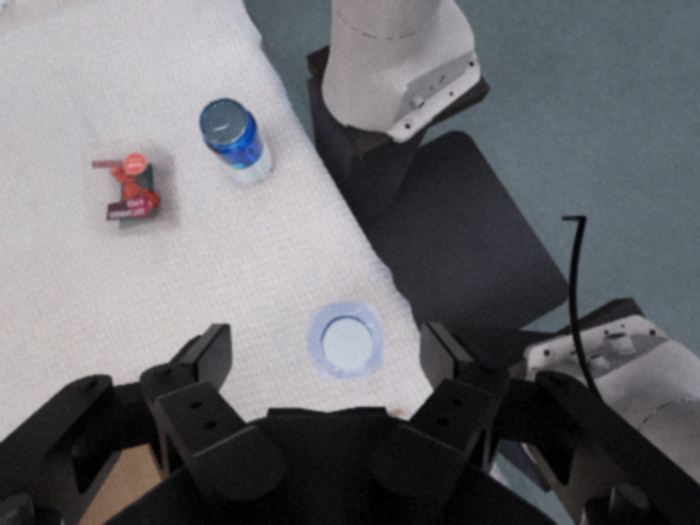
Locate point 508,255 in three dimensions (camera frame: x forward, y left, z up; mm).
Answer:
(1043, -493, 20)

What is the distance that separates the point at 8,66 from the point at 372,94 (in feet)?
1.859

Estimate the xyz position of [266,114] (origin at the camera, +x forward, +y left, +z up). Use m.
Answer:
(0.469, 0.125, 0.218)

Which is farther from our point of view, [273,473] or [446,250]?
[446,250]

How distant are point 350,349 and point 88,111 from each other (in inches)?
21.54

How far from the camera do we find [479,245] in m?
1.044

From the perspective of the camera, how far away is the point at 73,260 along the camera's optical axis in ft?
1.395

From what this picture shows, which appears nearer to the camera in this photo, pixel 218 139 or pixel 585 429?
pixel 585 429

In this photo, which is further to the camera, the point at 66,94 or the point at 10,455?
the point at 66,94

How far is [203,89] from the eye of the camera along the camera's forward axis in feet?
1.549

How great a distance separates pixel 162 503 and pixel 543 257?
3.867ft

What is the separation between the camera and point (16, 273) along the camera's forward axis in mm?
421

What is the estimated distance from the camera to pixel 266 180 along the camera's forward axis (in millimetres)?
452

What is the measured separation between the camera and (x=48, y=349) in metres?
0.407

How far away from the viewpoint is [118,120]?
458 millimetres

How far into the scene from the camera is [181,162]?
451 millimetres

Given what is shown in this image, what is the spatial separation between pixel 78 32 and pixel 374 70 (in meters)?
0.489
